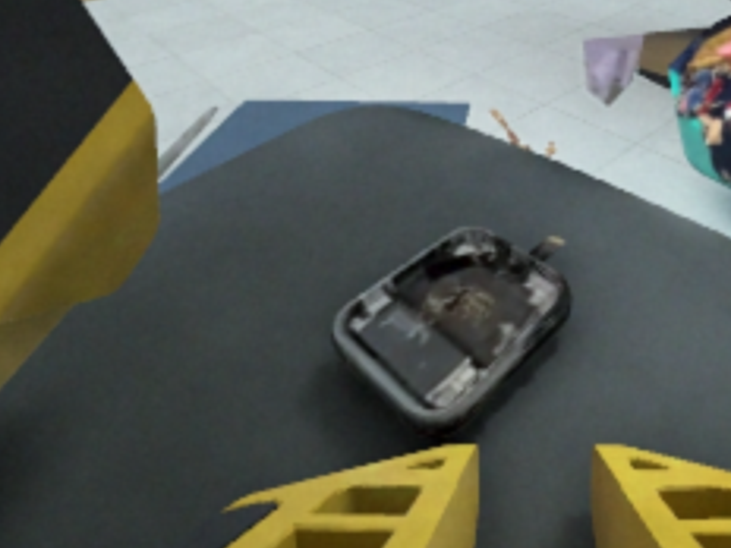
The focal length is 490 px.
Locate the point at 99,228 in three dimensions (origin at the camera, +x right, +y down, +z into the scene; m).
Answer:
(-0.033, -0.008, 0.087)

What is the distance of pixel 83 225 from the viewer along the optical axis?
0.082 meters

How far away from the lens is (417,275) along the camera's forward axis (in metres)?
0.122

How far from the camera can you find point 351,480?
73 millimetres

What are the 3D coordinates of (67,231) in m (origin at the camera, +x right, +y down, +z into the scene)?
(-0.034, -0.007, 0.079)

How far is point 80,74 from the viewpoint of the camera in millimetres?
75

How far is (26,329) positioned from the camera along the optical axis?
10.6 cm

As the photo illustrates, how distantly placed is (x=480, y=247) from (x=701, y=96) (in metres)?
1.048

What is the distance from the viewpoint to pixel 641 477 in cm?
6.1

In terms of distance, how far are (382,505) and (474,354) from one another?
0.039m

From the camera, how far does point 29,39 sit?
0.231ft

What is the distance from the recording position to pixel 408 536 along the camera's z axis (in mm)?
54
